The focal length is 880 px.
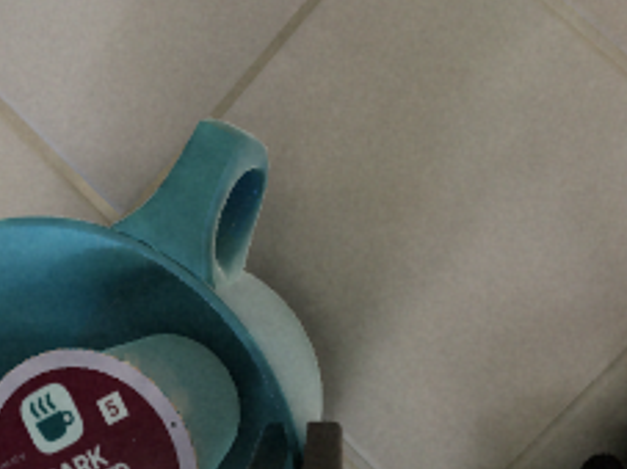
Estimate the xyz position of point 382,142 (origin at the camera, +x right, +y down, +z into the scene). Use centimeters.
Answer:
(1.7, -2.2, 20.9)

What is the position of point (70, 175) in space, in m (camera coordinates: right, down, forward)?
(-0.063, -0.016, 0.232)

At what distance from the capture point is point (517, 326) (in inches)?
8.04

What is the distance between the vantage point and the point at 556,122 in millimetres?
198

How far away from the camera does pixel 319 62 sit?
0.212 metres

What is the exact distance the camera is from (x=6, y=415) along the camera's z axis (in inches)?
7.17

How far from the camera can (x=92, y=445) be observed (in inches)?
6.96

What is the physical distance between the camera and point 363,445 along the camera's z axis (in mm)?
216

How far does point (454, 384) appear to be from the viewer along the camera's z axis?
8.24 inches

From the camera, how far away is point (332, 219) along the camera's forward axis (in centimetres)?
21.4

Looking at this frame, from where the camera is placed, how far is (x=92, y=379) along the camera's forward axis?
0.577 ft

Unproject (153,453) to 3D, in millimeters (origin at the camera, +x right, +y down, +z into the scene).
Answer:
(-31, 42, 174)
